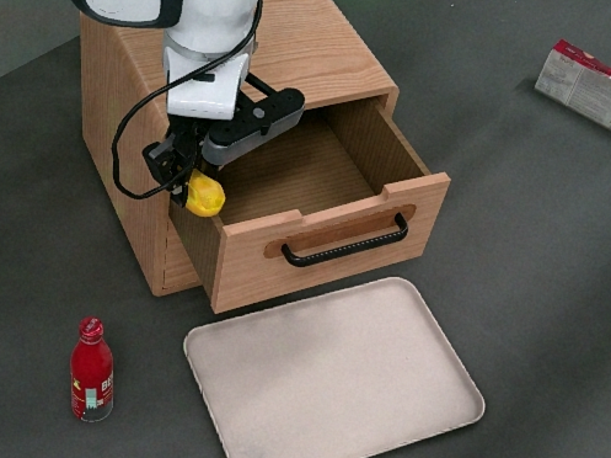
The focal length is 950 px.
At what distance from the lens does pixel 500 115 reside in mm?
1808

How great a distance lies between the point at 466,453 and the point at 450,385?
106mm

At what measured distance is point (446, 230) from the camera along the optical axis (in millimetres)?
1585

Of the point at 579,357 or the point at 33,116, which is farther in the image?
the point at 33,116

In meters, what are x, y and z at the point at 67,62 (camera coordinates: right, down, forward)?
(-0.434, -0.303, 1.717)

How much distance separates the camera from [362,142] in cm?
136.1

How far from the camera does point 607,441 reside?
1.360m

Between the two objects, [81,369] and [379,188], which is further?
[379,188]

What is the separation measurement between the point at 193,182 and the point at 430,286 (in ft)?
1.863

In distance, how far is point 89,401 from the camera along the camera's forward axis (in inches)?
47.71

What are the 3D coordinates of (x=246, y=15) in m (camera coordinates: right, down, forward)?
(-0.055, -0.197, 0.876)

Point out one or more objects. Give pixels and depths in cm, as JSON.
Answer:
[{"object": "red bottle", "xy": [89, 358], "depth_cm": 115.4}, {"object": "tray", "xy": [261, 401], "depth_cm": 131.0}]

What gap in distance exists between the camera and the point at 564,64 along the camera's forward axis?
70.96 inches

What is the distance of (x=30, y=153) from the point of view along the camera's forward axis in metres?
1.555

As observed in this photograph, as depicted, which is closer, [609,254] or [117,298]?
[117,298]

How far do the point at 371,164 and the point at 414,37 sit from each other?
2.178 ft

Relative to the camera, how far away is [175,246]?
4.371 ft

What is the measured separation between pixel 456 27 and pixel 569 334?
768 millimetres
